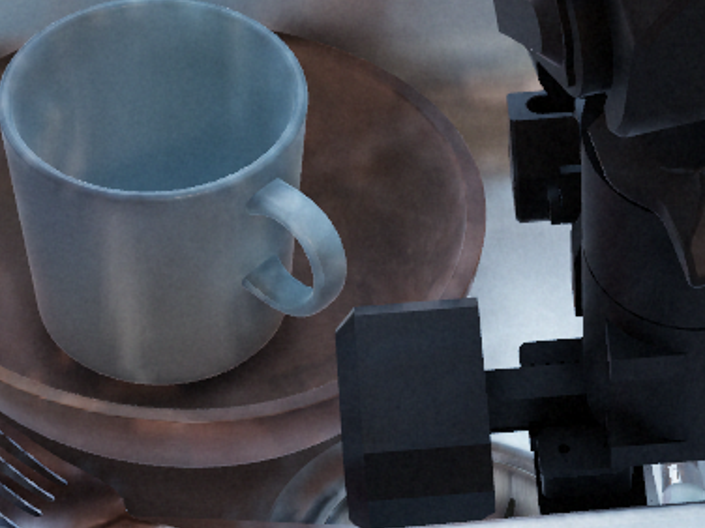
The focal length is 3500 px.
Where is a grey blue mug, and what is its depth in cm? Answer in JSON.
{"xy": [209, 96], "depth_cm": 108.5}
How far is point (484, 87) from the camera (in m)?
1.15
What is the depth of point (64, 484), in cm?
105.4
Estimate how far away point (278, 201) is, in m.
1.02
